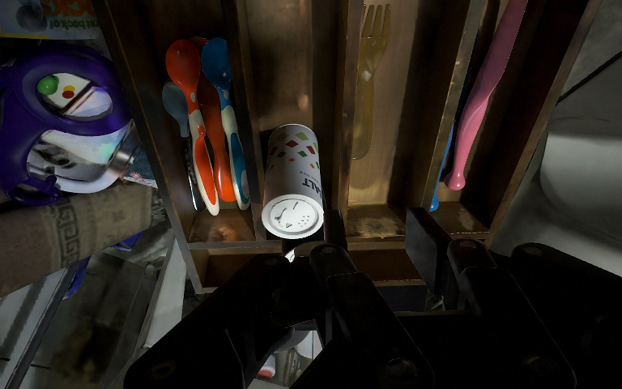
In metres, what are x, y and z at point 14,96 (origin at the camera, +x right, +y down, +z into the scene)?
(-0.495, -0.164, 0.644)

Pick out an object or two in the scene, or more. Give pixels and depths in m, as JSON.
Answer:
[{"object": "purple plastic ring", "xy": [28, 125], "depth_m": 0.681}, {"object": "orange spoon", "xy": [177, 62], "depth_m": 0.251}, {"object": "white jar", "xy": [297, 177], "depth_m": 0.260}]

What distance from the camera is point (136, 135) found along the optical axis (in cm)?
78.4

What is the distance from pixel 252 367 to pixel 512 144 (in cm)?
27.7

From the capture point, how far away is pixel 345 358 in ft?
0.273

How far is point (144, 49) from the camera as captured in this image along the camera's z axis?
257mm

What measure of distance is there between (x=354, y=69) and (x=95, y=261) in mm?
1372

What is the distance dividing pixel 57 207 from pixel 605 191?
1.012 m

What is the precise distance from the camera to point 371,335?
79 millimetres

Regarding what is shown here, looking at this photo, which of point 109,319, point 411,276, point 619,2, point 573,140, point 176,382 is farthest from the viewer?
point 109,319

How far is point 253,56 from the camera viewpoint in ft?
0.898

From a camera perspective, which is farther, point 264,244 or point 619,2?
point 619,2

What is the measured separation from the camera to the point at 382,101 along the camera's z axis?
0.989ft

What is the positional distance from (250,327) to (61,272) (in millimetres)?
1395

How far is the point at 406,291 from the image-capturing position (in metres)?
0.462

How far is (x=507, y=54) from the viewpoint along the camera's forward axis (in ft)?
0.828

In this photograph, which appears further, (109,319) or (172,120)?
(109,319)

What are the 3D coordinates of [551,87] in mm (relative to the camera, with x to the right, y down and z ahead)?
(159, -70, 254)
